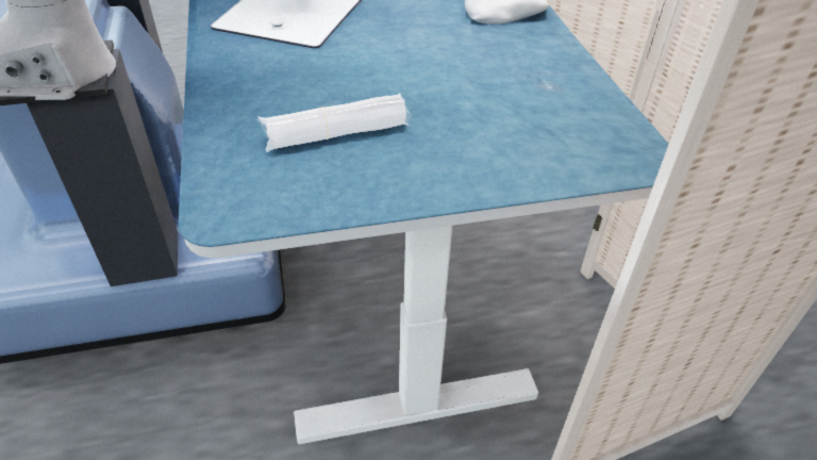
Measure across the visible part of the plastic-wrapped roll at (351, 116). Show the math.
Physical size ≈ 21.9 cm
Edge pixels: (266, 133), (406, 106)
Size in pixels = √((406 - 266)² + (133 - 106)²) = 143 px
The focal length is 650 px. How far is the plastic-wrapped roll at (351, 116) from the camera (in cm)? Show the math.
Depth = focal length · physical size / size in pixels = 650 · 21.9 / 143 = 99.5 cm
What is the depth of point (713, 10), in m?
1.18
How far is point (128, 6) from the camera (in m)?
1.50
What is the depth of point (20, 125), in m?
1.31
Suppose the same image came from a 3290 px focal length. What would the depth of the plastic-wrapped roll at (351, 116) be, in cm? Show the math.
Depth = focal length · physical size / size in pixels = 3290 · 21.9 / 143 = 503.9 cm
